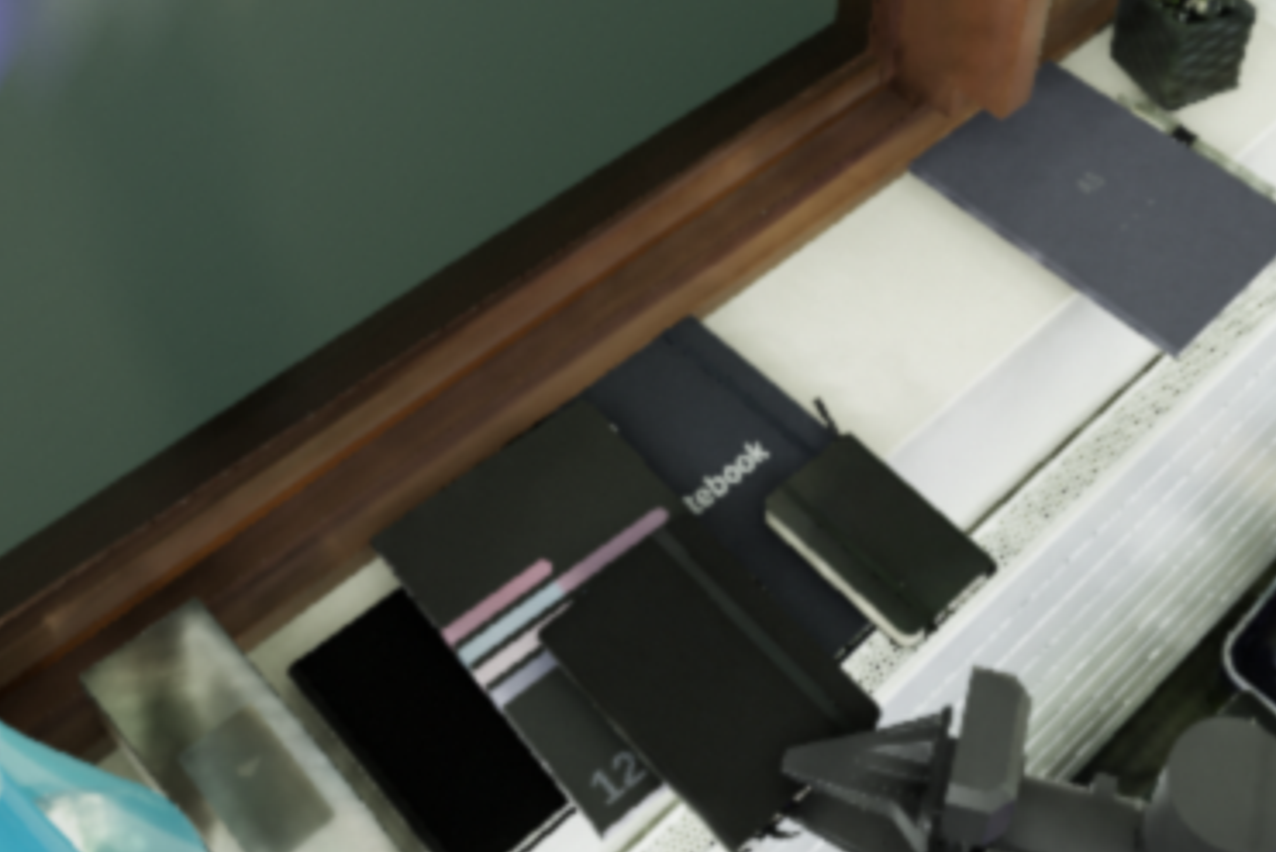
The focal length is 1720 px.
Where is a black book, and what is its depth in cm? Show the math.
Location: (688, 619)
Edge pixels: (653, 772), (803, 630)
Apparent size = √((803 − 653)² + (772 − 630)²) = 207 px
True size ≈ 9.5 cm
Distance from the camera = focal length × true size / apparent size = 1720 × 9.5 / 207 = 78.9 cm
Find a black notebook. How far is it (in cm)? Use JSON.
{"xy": [543, 505], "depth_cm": 87.9}
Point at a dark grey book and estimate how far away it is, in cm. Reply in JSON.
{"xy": [1157, 222], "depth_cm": 106.4}
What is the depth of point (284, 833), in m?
0.73
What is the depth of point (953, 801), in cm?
68.7
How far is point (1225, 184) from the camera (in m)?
1.09
